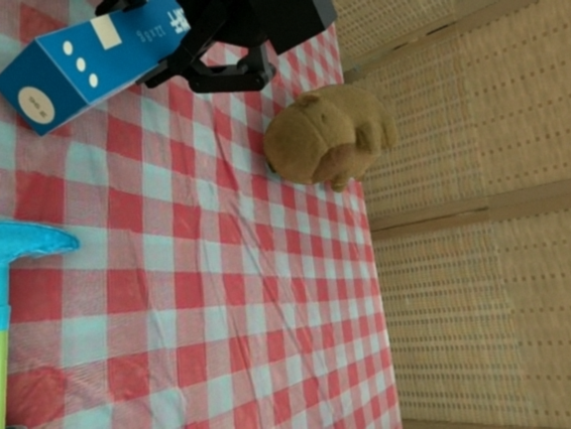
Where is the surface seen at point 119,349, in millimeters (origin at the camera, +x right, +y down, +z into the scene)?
(-120, 97, 269)

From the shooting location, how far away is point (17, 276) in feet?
0.745

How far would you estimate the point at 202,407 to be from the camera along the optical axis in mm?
317

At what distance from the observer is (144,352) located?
284 millimetres

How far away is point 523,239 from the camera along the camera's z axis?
0.765m

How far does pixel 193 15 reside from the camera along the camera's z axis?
0.772 feet

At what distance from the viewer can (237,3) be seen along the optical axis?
8.75 inches

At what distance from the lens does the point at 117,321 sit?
27.2cm

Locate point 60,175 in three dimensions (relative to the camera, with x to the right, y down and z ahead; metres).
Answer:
(-0.157, -0.027, 0.261)

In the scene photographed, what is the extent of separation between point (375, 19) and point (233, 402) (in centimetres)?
83.0

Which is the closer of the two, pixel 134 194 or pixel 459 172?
pixel 134 194

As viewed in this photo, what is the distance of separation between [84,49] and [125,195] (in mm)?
115

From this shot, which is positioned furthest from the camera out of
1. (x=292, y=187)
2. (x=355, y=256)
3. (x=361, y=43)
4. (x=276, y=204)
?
(x=361, y=43)

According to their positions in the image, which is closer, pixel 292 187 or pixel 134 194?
pixel 134 194

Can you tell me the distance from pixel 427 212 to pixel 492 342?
1.021ft

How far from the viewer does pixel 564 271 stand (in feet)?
2.357

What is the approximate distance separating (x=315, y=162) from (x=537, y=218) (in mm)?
601

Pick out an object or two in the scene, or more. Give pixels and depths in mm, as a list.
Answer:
- blue box [61, 85]: 212 mm
